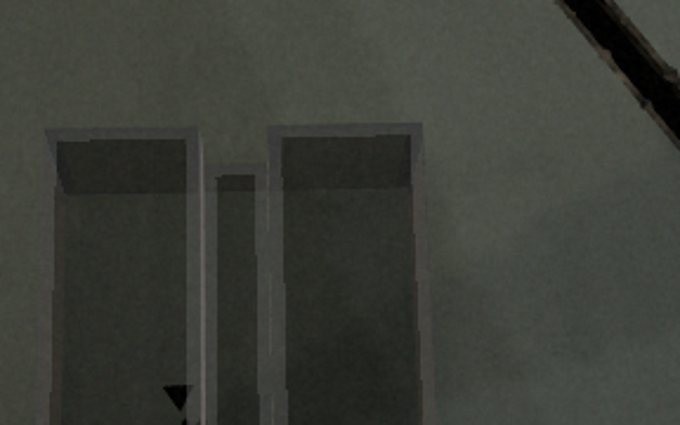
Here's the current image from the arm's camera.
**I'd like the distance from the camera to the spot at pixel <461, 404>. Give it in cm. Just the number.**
13.3

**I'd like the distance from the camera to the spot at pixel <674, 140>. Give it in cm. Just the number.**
14.1

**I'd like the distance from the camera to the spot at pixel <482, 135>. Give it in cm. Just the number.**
14.0

